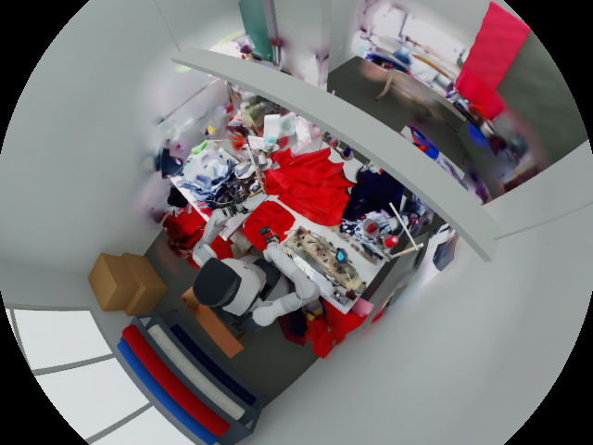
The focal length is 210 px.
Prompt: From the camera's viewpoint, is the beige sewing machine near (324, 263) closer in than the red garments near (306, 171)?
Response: Yep.

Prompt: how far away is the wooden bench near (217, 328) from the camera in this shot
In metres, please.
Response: 1.59 m.

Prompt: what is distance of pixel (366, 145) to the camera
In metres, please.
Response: 0.41 m.

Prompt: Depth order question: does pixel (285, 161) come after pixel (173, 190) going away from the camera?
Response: Nope.

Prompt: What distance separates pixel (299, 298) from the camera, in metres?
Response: 1.01 m.

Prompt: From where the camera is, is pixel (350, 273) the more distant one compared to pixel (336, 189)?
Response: Nope.

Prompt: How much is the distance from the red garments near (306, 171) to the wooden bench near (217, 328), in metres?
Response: 1.52 m.

